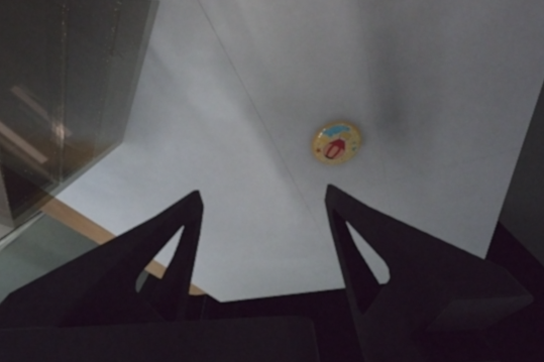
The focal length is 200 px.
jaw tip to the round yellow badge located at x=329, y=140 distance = 90 millimetres
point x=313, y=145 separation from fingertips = 85 millimetres
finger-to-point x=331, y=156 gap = 95 millimetres
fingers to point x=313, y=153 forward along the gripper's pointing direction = 73 millimetres
